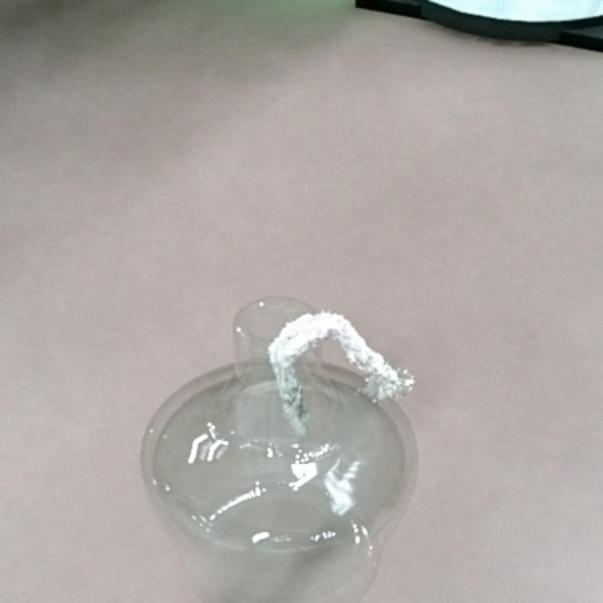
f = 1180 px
Input: Estimate the real-world distance between point column 559, row 435 and point column 491, row 133. Tell me briefly.
Output: Looks like 222 millimetres.
Input: Can you tell how far the clear glass vessel seen at column 260, row 498 is from the camera? Tell me briefly.
Output: 305 millimetres or so.
Input: If I drew a straight line from the clear glass vessel seen at column 260, row 498 to point column 141, row 2, how long would it be? Tell me briefly.
Output: 489 millimetres
Input: Is the distance from the camera to point column 72, row 284 smaller than the distance from the camera to point column 559, row 435? Write 1 for yes and 0 for no.
Output: 0
Input: Which is nearer in depth, point column 141, row 2 or point column 491, row 133? Tell me briefly.
Output: Point column 491, row 133, by the look of it.
